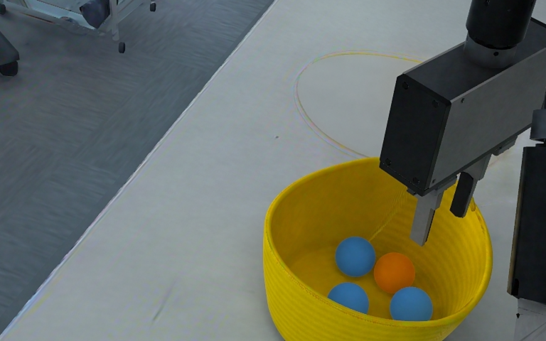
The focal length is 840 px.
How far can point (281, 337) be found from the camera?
2.547ft

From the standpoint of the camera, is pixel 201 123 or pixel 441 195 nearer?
pixel 441 195

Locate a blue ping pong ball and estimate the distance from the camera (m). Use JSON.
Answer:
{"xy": [362, 260], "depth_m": 0.802}

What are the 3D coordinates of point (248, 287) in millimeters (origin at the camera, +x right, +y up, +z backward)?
(-24, -115, -818)

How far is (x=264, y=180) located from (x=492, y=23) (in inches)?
16.34

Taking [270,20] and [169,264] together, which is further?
[270,20]

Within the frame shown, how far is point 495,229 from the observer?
90.8 cm

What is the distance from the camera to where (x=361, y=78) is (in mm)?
1101

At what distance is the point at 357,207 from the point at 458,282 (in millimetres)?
125

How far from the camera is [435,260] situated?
0.822m

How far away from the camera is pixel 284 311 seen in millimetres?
728

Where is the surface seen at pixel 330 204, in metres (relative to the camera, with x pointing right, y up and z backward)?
(0.057, -0.034, -0.828)

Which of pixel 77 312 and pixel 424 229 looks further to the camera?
pixel 77 312

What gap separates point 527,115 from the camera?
2.183 ft

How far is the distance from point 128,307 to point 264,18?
21.59 inches

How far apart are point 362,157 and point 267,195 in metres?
0.133

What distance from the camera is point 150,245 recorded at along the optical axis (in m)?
0.849

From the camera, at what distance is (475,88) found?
0.572 meters

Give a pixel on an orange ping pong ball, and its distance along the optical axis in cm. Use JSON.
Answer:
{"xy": [396, 268], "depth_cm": 79.1}
